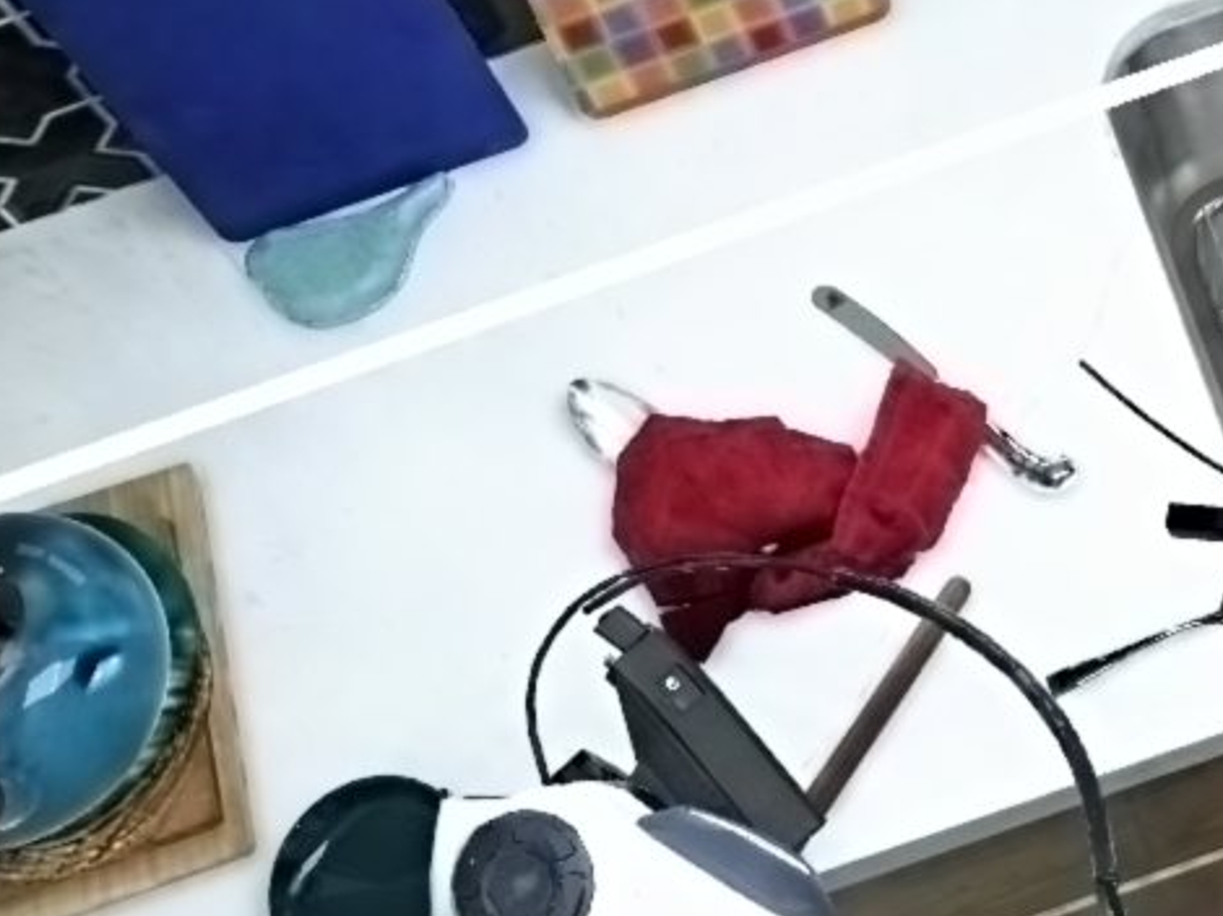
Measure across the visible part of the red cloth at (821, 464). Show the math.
Physical span ≈ 23.5 cm
Edges: (619, 454), (970, 472)
Span in the image = √((970 - 619)² + (472 - 454)²) = 351 px
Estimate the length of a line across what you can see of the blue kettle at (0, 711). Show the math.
Physical span ≈ 20.2 cm
Edges: (0, 512), (0, 848)
Span in the image = 848 - 512 = 336 px
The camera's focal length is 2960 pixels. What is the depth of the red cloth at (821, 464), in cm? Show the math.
Distance from the camera = focal length × physical span / span in the image = 2960 × 23.5 / 351 = 198.2 cm
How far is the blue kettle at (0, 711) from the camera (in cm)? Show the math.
Distance from the camera = focal length × physical span / span in the image = 2960 × 20.2 / 336 = 178.0 cm
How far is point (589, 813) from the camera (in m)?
1.379
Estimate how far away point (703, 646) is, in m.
1.836
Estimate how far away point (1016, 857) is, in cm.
188.4
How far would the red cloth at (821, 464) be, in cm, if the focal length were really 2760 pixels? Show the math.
Distance from the camera = focal length × physical span / span in the image = 2760 × 23.5 / 351 = 184.8 cm
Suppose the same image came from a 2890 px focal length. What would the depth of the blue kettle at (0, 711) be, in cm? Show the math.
Distance from the camera = focal length × physical span / span in the image = 2890 × 20.2 / 336 = 173.7 cm
